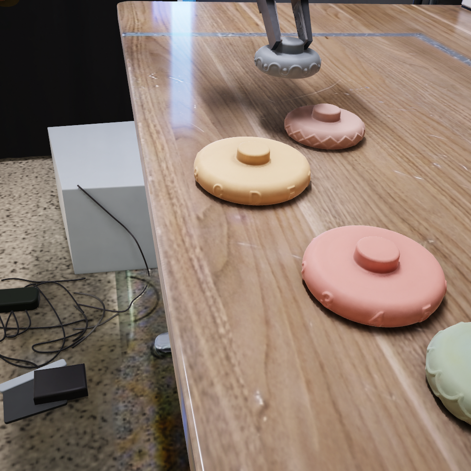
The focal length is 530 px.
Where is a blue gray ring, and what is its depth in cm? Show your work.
Pixel: (290, 50)
Endpoints: (254, 57), (320, 57)
Apparent span = 320 - 254 = 66 px
True span ≈ 6.0 cm
Distance = focal length × true span / apparent span = 530 × 6.0 / 66 = 48.2 cm
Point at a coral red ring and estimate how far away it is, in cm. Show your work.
Pixel: (403, 291)
Endpoints: (304, 253), (442, 299)
Apparent span = √((442 - 304)² + (299 - 253)²) = 145 px
True span ≈ 8.3 cm
Distance = focal length × true span / apparent span = 530 × 8.3 / 145 = 30.3 cm
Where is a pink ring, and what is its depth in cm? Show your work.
Pixel: (332, 131)
Endpoints: (284, 126), (365, 126)
Apparent span = 365 - 284 = 81 px
True span ≈ 7.5 cm
Distance = focal length × true span / apparent span = 530 × 7.5 / 81 = 49.1 cm
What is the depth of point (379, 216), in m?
0.395
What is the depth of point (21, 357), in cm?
137.5
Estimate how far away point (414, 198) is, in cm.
42.1
